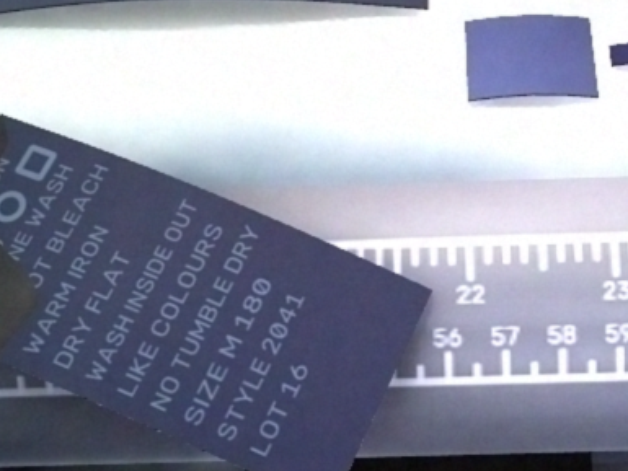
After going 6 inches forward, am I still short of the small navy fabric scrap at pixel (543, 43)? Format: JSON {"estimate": false}
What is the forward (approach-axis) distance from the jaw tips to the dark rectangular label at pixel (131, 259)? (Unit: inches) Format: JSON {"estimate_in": 2.1}
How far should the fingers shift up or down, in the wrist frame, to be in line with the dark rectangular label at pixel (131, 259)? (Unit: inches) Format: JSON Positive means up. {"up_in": -1.2}
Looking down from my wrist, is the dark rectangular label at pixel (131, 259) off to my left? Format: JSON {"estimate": true}
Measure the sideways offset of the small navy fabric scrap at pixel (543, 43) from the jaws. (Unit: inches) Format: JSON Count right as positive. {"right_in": 0.7}
